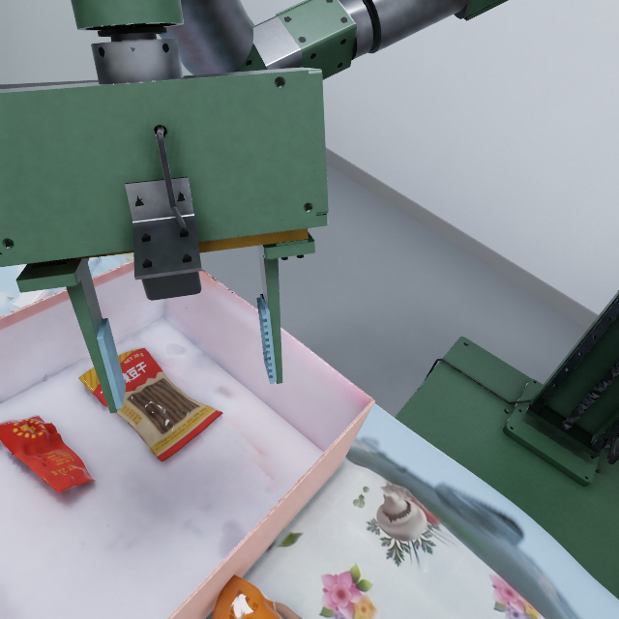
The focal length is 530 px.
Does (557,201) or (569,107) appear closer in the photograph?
(569,107)

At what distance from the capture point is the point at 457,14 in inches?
22.39

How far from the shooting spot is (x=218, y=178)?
237 mm

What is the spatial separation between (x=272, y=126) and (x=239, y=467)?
0.39 metres

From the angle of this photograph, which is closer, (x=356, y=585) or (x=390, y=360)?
(x=356, y=585)

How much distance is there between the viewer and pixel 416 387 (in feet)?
4.59

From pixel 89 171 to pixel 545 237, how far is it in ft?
6.17

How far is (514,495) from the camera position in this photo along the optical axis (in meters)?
0.89

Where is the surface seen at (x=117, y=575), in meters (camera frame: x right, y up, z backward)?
(-0.158, -0.219, -0.433)

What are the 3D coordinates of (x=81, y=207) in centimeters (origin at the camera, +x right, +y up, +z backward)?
(-9.9, 4.4, -22.9)

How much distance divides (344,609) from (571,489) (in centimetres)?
64.5

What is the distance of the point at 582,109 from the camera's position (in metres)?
1.64

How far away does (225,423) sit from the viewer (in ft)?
1.86

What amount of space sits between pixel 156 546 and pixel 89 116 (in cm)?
37.7

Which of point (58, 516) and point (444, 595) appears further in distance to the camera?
point (444, 595)

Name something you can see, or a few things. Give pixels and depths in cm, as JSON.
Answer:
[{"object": "red yellow packet", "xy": [153, 394], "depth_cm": 55.7}]

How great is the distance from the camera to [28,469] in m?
0.48

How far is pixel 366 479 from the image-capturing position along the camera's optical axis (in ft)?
1.83
